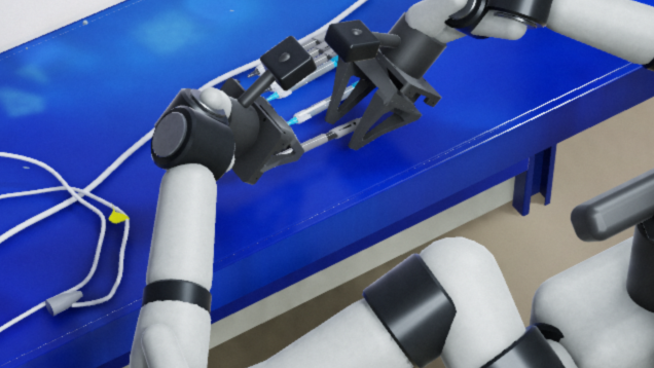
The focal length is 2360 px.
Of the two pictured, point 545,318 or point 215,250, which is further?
point 215,250

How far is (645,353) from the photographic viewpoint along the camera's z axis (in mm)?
2098

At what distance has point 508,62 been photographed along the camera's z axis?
261.1 centimetres

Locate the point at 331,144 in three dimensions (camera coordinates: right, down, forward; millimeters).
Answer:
(5, -42, 2524)

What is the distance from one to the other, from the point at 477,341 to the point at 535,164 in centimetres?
133.4

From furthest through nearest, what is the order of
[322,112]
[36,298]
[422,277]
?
1. [322,112]
2. [36,298]
3. [422,277]

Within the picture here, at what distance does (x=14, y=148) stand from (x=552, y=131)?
58.6 cm

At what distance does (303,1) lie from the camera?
8.779 feet

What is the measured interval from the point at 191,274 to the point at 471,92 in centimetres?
53.1

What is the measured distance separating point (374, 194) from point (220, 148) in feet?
0.945

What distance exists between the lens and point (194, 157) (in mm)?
2220

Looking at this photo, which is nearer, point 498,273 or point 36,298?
point 498,273

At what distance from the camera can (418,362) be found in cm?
207.8

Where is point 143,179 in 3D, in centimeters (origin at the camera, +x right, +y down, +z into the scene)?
(-19.4, -0.5, 248.7)

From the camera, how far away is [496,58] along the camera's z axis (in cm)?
261.6

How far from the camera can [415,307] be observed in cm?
206.1

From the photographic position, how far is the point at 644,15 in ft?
7.903

